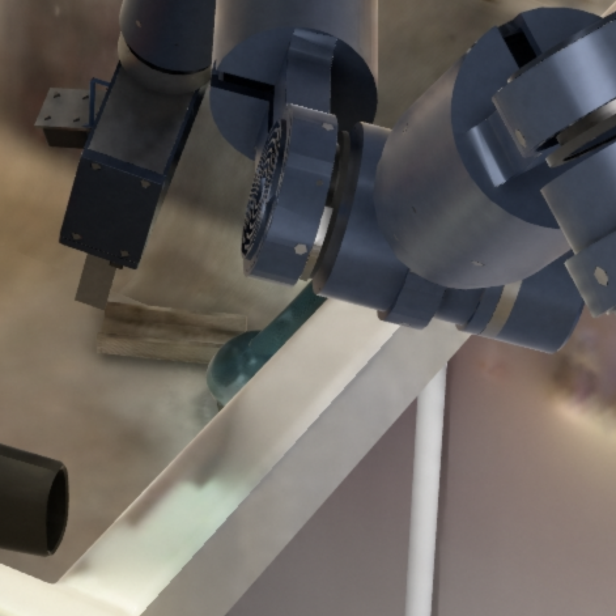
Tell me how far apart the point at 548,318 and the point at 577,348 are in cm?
69.0

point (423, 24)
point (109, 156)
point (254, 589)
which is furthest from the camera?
point (254, 589)

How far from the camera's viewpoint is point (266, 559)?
1646 millimetres

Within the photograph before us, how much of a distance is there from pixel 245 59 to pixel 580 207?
0.395 meters

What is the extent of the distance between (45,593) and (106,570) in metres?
0.028

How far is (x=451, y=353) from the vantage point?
1.763 meters

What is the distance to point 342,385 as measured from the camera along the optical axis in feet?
5.436

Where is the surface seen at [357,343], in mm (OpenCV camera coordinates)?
(22, 16, 1675)

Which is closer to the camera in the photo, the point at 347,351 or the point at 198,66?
the point at 347,351

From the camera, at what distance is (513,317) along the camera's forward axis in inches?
61.28

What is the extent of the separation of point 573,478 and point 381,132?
0.777 metres

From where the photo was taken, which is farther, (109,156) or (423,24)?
(423,24)

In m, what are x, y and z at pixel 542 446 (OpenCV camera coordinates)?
(0.142, 0.084, 2.303)

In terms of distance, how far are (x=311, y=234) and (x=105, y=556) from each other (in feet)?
0.525

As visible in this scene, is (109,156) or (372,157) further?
(109,156)

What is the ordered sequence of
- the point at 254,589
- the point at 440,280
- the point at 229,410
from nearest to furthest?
1. the point at 440,280
2. the point at 229,410
3. the point at 254,589

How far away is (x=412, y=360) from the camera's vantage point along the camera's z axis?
1721 mm

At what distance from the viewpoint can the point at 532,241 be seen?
137.8 centimetres

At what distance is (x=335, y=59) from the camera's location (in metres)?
1.618

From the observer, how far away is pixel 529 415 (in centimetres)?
229.4

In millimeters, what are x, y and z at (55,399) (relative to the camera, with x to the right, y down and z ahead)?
(-136, 49, 2052)

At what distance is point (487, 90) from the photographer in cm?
135.7

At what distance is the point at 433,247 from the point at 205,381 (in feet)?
2.078
